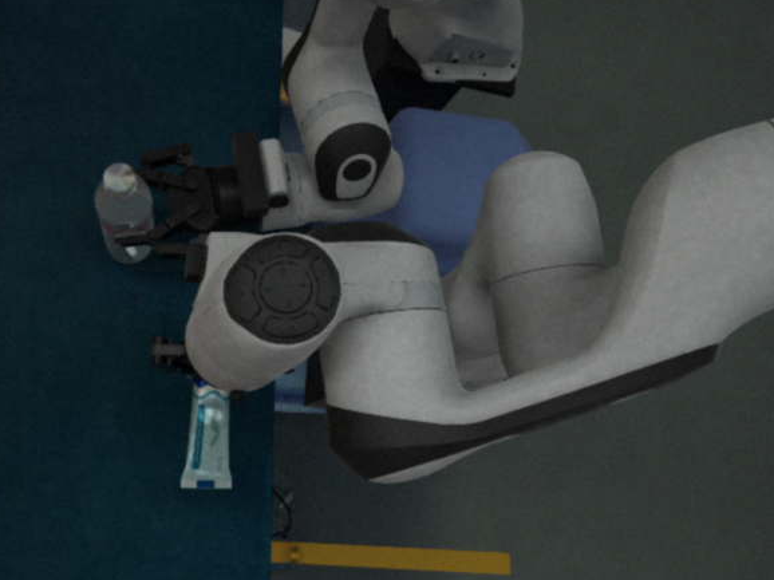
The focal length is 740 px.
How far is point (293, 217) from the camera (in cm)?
87.2
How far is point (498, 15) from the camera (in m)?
1.062
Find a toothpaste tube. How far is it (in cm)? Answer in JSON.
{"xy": [208, 425], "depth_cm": 74.7}
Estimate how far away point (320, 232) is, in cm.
51.9
